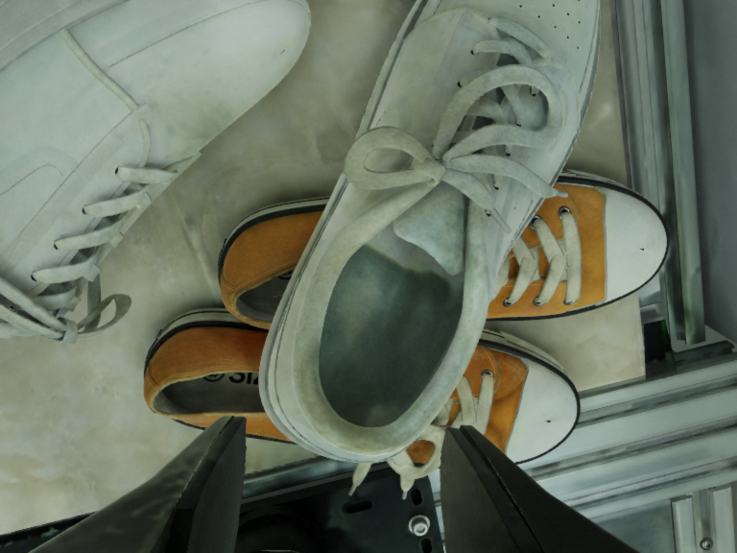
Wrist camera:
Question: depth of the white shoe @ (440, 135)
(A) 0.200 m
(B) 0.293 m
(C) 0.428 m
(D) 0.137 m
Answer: B

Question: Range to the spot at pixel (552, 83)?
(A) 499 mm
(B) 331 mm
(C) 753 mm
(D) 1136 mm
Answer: B

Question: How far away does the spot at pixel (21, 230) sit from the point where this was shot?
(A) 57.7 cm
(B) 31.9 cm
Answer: B

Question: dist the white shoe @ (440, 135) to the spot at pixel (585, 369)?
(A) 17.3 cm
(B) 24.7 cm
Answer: B

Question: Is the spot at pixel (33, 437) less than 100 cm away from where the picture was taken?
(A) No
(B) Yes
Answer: B

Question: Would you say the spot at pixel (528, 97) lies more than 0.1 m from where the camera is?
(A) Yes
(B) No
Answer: A

